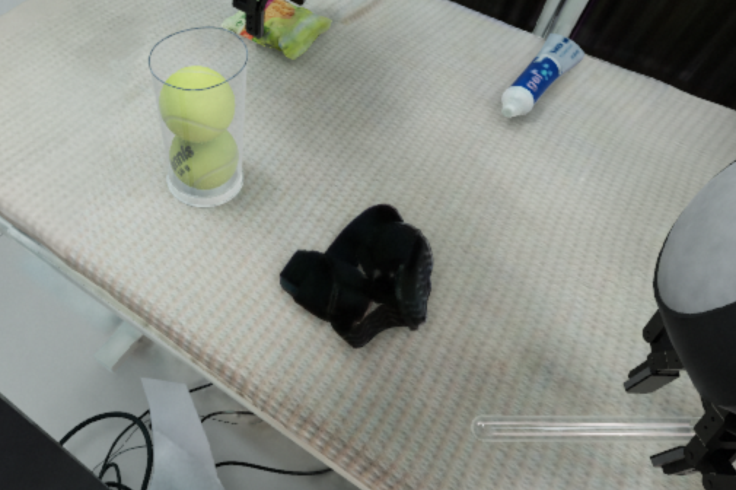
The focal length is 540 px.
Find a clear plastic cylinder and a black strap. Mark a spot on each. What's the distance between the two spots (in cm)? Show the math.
Clear plastic cylinder: at (196, 146), depth ~ 46.1 cm
Black strap: at (375, 239), depth ~ 48.6 cm
Gap in the image plane ~ 17.5 cm
Depth gap = 48.6 - 46.1 = 2.5 cm
Total distance = sqrt(gap in the image plane**2 + depth gap**2) = sqrt(17.5**2 + 2.5**2) = 17.7 cm
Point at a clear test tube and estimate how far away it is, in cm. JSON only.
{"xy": [577, 433], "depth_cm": 41.0}
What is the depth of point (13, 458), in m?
0.490
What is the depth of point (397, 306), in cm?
46.7
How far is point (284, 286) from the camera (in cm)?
47.2
